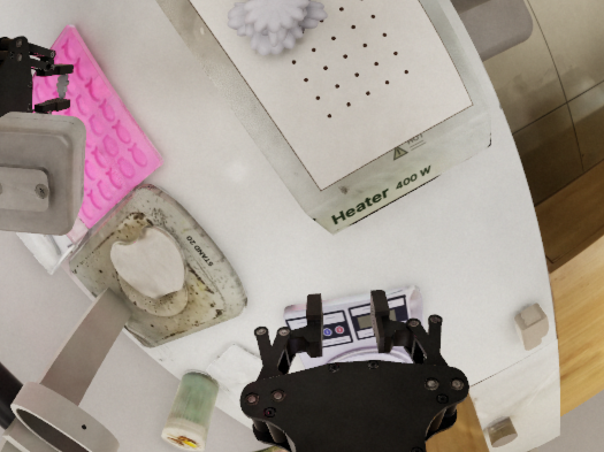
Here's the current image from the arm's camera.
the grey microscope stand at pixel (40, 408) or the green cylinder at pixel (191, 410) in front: grey microscope stand
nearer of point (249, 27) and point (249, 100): point (249, 27)
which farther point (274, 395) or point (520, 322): point (520, 322)
